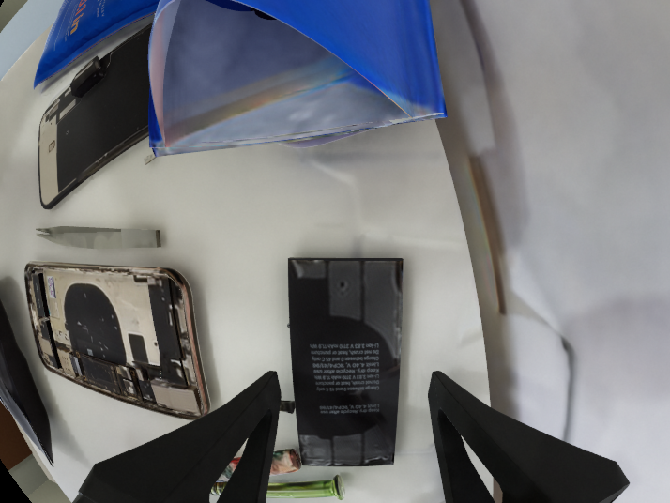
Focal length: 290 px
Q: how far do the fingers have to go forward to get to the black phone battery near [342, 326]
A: 1.2 centimeters
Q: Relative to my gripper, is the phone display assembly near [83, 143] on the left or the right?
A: left
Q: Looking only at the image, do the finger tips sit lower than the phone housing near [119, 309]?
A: yes
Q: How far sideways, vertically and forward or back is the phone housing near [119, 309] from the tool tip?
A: left by 11.5 centimeters, up by 1.8 centimeters, forward by 1.4 centimeters
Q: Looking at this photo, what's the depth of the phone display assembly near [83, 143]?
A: 10.3 centimeters
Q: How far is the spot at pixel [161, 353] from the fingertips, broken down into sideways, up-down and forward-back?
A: left by 8.9 centimeters, up by 0.1 centimeters, forward by 0.7 centimeters
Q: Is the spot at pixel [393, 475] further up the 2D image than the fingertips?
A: no
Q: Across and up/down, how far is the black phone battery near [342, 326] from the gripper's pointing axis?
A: left by 0.4 centimeters, up by 2.0 centimeters
